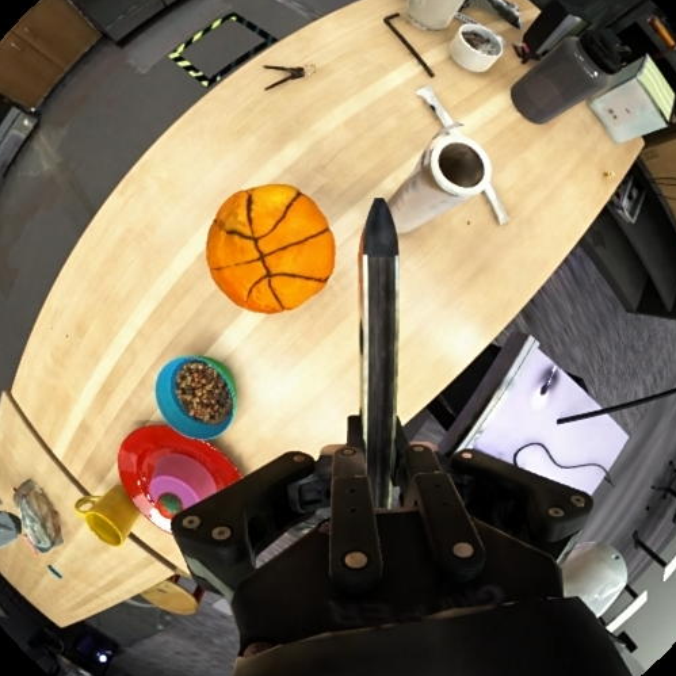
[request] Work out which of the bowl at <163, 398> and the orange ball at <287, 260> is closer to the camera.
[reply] orange ball
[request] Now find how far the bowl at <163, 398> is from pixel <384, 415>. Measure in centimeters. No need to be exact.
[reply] 38
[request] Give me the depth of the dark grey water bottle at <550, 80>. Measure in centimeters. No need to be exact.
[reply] 26
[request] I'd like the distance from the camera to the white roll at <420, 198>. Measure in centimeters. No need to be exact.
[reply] 25
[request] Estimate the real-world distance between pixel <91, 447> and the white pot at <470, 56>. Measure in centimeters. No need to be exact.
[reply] 96
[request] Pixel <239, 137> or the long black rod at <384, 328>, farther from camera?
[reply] pixel <239, 137>
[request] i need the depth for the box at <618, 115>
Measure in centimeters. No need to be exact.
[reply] 32
